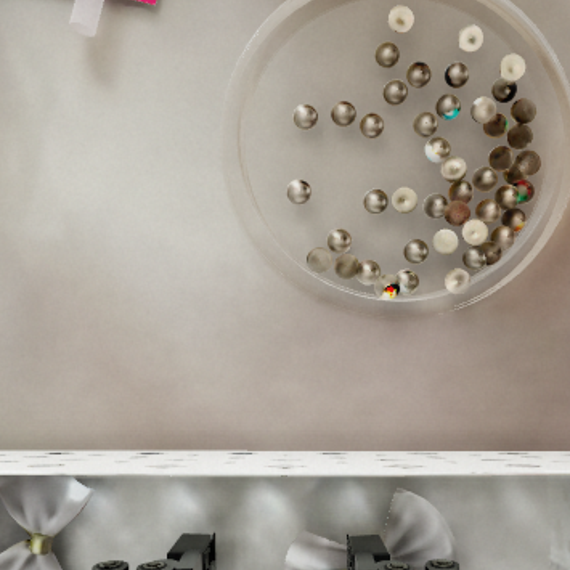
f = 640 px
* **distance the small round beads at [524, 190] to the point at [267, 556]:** 12.3 centimetres
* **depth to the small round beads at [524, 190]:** 17.6 centimetres
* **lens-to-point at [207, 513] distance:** 17.2 centimetres
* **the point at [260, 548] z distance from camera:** 17.1 centimetres
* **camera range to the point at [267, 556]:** 17.0 centimetres
